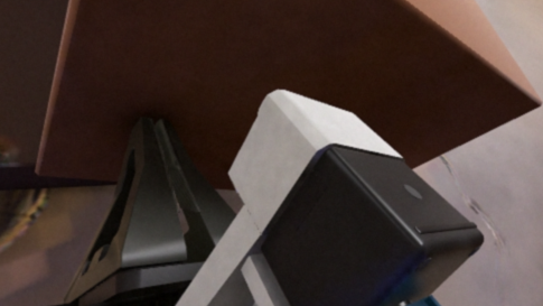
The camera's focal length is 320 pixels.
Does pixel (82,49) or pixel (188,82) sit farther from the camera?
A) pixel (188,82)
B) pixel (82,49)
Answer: A
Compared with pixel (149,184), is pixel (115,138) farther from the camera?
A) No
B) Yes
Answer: B
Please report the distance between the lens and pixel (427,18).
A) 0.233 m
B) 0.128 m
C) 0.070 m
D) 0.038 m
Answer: B
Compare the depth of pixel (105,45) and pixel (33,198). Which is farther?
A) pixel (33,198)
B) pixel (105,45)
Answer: A
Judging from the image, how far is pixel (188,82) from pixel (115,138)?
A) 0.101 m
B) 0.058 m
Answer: B
